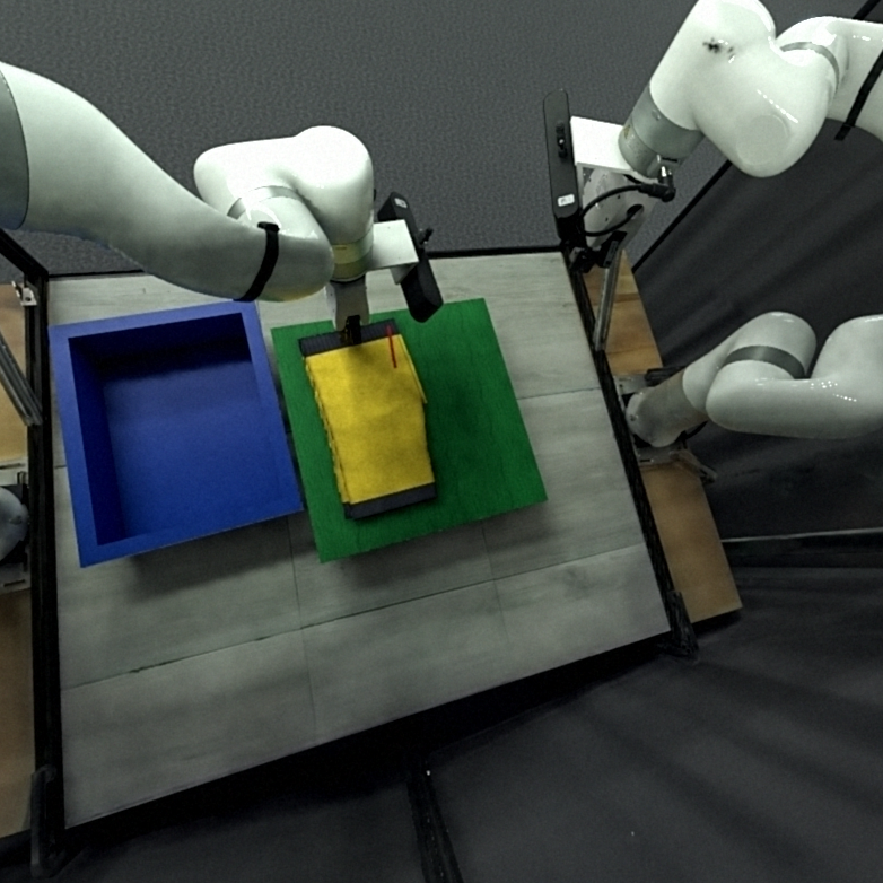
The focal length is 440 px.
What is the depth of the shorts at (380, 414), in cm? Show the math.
Physical size ~ 15.9 cm
Edges: (326, 429), (426, 402)
Size in the image = sqrt((426 - 326)**2 + (429 - 402)**2) = 104 px
Depth = focal length * physical size / size in the image = 440 * 15.9 / 104 = 67.3 cm
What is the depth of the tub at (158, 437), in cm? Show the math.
Physical size ~ 34.4 cm
Edges: (159, 310), (192, 539)
Size in the image = sqrt((192 - 159)**2 + (539 - 310)**2) = 231 px
Depth = focal length * physical size / size in the image = 440 * 34.4 / 231 = 65.5 cm
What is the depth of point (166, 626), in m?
0.634
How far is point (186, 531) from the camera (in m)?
0.599
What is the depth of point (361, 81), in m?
1.948
